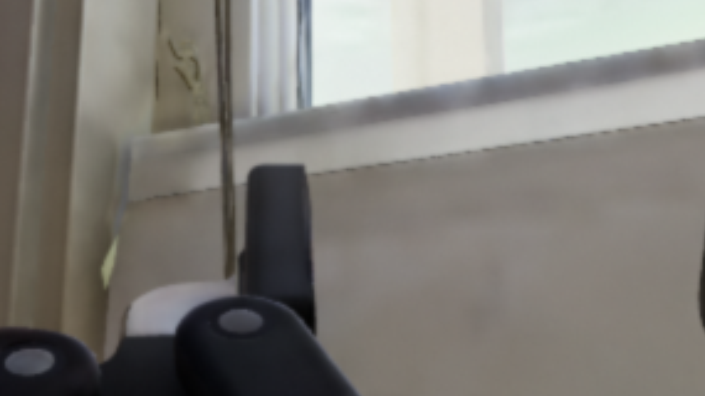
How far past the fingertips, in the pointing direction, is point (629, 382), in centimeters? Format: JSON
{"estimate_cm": 13.7}
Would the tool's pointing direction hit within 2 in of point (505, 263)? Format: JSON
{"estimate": false}
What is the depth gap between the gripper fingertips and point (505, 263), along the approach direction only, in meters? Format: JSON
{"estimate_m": 0.171}
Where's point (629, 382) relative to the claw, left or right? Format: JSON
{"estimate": "right"}
